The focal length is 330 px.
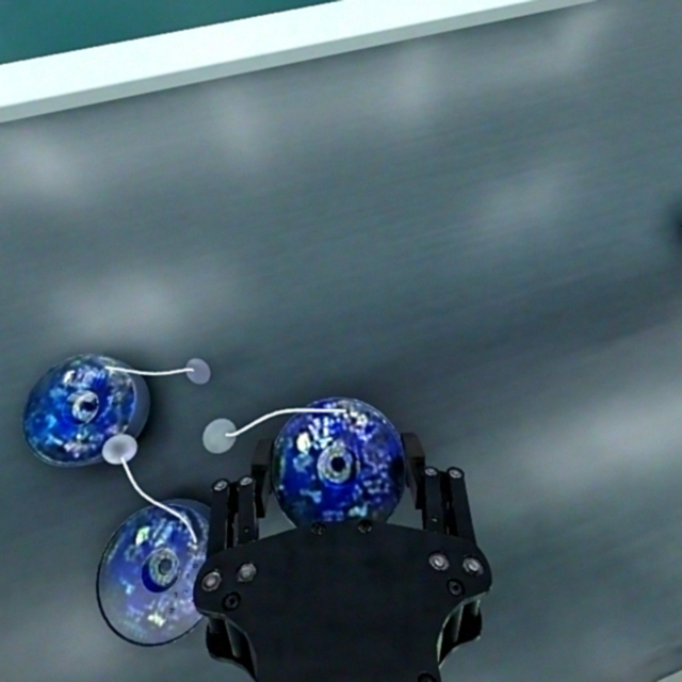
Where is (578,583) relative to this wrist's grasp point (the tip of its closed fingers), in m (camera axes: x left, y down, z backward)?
(-0.139, 0.084, -0.024)

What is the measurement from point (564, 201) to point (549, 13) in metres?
0.224

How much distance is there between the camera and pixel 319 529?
11.5 cm

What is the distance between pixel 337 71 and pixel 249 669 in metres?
0.398

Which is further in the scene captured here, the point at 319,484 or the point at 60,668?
the point at 60,668

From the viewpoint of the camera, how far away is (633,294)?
24.3 cm

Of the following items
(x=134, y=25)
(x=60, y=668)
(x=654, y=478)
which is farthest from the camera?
(x=134, y=25)

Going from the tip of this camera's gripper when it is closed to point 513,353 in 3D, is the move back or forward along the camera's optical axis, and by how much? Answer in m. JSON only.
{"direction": "forward", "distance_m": 0.062}

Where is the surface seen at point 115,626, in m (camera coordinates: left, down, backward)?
(0.113, 0.143, -0.165)

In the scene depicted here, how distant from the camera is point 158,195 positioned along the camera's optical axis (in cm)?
25.9

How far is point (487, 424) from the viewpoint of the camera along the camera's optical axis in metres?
0.215

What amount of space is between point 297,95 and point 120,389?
0.918ft

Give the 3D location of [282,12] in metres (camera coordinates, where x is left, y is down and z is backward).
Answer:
(0.053, -0.302, -0.302)

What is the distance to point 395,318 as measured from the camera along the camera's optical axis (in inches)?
9.22

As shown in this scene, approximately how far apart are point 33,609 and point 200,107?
37.0 cm

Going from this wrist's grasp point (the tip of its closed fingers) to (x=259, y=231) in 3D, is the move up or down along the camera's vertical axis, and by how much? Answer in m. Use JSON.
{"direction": "up", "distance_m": 0.141}

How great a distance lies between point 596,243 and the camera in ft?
0.834

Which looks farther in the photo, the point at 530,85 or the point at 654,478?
the point at 530,85

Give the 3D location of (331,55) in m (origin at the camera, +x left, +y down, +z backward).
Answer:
(0.008, -0.265, -0.305)

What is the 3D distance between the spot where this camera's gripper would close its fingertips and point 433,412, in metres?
0.080

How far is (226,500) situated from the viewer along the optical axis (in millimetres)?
131

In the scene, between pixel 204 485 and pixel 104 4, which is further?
pixel 104 4

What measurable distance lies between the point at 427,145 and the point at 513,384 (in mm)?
207

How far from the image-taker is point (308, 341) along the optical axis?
228mm

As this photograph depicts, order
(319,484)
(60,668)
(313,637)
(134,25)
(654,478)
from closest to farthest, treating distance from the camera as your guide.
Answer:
1. (313,637)
2. (319,484)
3. (60,668)
4. (654,478)
5. (134,25)

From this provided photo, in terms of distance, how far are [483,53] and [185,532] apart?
1.483 ft

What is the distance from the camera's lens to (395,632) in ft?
0.282
